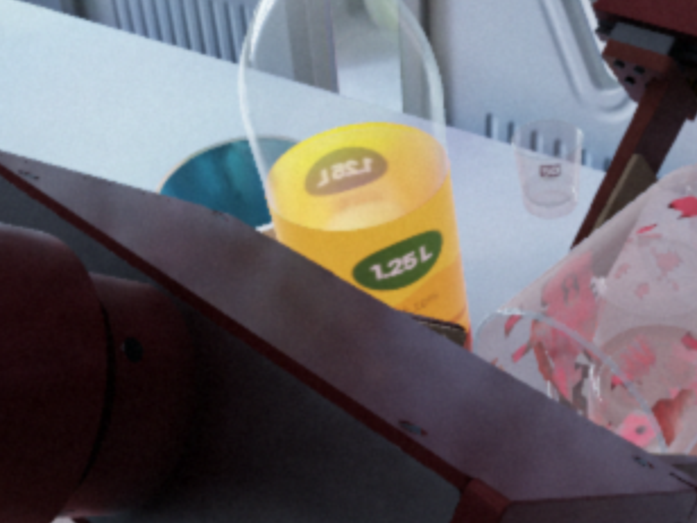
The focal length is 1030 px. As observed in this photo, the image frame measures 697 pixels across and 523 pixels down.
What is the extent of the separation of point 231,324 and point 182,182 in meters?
0.463

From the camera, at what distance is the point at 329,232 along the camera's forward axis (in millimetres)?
443

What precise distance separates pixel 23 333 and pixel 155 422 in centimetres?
2.8

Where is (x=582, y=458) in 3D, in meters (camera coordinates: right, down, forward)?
(0.037, 0.031, 0.162)

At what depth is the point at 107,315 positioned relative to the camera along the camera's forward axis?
0.151 metres

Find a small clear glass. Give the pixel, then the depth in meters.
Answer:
(546, 170), 0.630 meters

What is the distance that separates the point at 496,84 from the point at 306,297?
0.588 meters

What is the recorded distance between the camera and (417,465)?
0.132m

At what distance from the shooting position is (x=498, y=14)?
0.726 meters

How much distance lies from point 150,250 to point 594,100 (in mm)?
567

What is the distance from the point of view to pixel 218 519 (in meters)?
0.152

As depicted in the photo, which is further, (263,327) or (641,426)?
(641,426)

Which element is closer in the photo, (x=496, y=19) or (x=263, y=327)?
(x=263, y=327)

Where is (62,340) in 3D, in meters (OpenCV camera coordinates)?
(-0.037, 0.010, 0.136)

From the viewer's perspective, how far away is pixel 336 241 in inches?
17.52

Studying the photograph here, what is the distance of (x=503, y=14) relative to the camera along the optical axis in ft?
2.372

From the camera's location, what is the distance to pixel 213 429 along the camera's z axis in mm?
156

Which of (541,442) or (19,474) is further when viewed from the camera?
(541,442)
